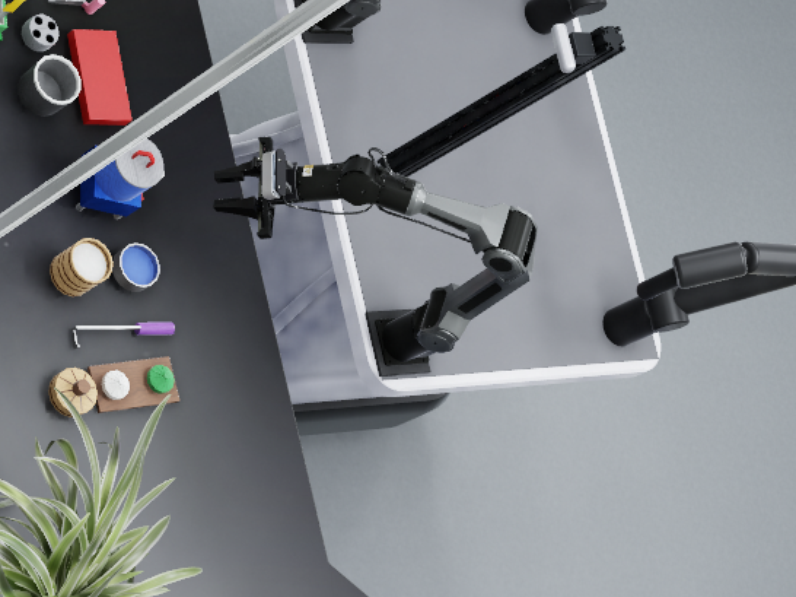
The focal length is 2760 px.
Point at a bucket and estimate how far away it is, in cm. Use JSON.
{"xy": [41, 81], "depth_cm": 439.8}
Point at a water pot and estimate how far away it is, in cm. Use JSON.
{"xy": [137, 263], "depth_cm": 436.3}
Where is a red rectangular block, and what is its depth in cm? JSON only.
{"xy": [88, 56], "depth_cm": 444.2}
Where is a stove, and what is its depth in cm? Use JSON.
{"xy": [105, 191], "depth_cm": 431.3}
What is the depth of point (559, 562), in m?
5.677
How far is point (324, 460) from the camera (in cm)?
544.3
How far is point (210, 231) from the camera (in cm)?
448.7
